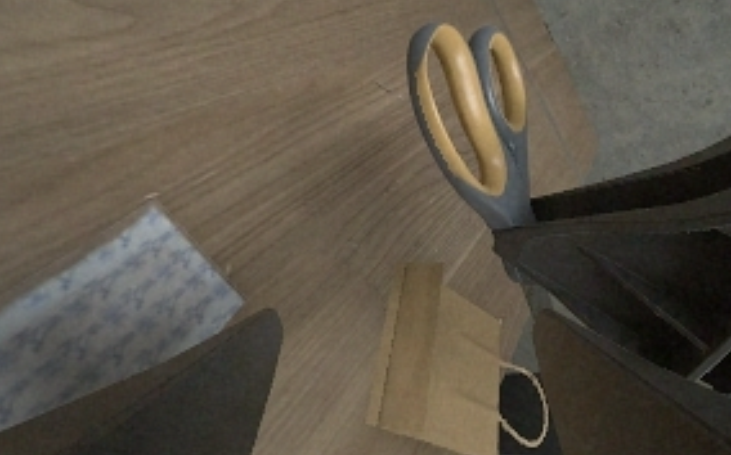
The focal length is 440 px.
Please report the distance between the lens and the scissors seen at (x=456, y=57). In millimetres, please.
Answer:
Approximately 158 mm.
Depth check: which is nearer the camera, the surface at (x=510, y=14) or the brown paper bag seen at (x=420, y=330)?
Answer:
Should be the brown paper bag seen at (x=420, y=330).
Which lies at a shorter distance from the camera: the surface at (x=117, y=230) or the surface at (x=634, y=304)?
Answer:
The surface at (x=634, y=304) is nearer the lens.
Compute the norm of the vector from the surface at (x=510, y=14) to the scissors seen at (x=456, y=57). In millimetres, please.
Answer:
It comes to 626 mm.
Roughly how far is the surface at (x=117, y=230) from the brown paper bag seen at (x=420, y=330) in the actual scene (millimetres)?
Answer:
About 190 mm apart.
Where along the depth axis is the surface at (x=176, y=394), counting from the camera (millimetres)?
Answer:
Depth: 69 mm.
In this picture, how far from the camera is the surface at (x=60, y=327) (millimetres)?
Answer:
That's 192 mm.
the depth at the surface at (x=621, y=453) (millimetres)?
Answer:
That's 68 mm.
